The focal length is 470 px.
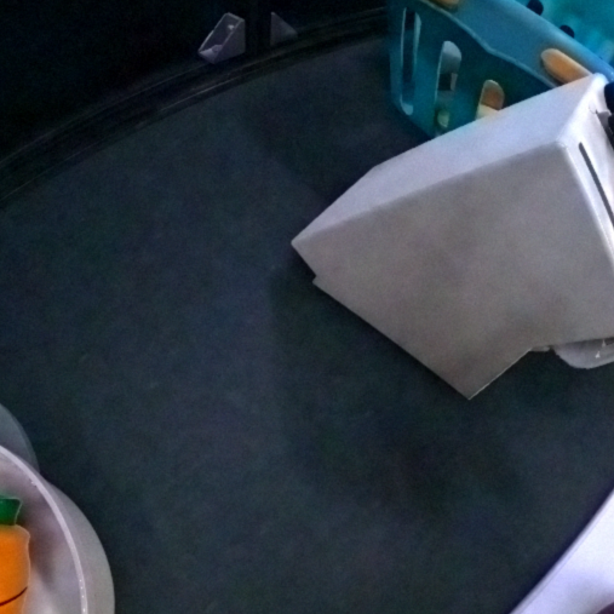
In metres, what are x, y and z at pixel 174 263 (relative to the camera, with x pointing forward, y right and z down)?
(0.235, -0.067, -0.023)

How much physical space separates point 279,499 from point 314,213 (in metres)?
0.153

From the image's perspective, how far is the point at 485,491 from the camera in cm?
19.3

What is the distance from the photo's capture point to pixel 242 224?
251 mm

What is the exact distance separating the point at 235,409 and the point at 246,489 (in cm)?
3.5

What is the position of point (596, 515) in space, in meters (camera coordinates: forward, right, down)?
(0.188, 0.146, 0.094)

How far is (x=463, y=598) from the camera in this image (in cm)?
16.8

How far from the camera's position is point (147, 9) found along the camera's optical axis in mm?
245

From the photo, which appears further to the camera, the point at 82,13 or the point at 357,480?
the point at 82,13

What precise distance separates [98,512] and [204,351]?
0.086 m

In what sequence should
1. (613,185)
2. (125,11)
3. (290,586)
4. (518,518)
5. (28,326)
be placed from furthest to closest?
(125,11) > (28,326) > (518,518) > (290,586) > (613,185)

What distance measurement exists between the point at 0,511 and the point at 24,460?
0.107ft

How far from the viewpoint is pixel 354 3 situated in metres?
0.364

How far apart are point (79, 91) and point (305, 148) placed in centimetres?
14.8

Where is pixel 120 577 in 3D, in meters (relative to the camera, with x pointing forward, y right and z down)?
(0.157, -0.074, 0.108)

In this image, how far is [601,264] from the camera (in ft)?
0.389

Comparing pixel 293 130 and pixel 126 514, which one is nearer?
pixel 126 514

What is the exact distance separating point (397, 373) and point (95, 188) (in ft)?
0.657

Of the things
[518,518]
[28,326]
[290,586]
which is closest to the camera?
[290,586]

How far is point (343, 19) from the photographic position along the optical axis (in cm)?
35.6

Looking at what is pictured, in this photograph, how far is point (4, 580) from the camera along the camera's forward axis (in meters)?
0.123

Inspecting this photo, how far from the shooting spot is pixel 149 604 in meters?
0.153

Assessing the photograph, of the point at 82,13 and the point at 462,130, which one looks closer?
the point at 462,130
